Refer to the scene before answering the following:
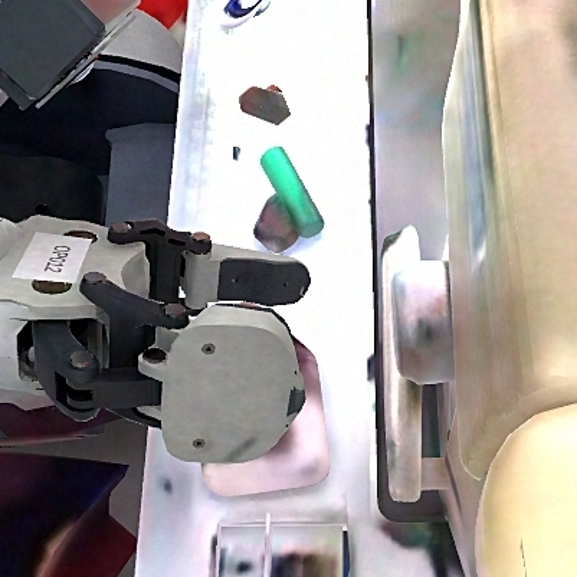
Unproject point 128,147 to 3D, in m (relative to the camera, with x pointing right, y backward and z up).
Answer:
(-0.227, -1.106, 0.199)

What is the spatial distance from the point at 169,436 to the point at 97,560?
0.771 m

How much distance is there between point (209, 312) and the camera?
0.242 metres

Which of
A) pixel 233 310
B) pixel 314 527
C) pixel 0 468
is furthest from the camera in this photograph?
pixel 0 468

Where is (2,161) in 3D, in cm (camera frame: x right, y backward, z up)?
(-38.5, -104.8, 16.8)

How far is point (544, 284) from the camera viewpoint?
16.8 centimetres

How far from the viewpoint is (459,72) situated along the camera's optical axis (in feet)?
0.767

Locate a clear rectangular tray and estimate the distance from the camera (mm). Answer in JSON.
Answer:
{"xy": [269, 566], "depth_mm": 350}

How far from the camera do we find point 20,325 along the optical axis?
254mm

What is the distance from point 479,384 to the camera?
0.643 ft

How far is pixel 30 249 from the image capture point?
28.4 centimetres

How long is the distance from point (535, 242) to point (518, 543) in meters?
0.068

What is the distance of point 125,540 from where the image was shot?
1015mm

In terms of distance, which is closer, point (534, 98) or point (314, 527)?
point (534, 98)

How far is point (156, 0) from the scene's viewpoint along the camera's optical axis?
150.7 cm

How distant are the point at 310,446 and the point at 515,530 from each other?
21.9 centimetres

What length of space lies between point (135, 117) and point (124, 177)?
8.8 centimetres

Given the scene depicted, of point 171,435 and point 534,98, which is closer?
point 534,98
